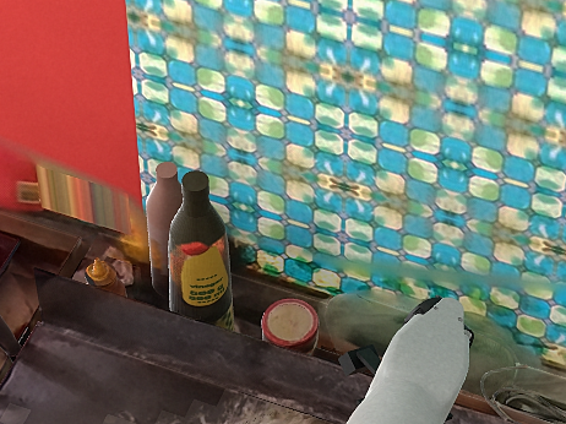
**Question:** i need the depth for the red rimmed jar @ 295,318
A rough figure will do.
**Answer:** approx. 2.6 m

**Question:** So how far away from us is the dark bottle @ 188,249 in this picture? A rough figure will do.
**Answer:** approx. 2.6 m

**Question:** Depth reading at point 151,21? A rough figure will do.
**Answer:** approx. 2.5 m

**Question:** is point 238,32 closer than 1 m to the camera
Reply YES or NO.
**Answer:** NO

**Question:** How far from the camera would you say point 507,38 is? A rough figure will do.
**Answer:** approx. 2.3 m

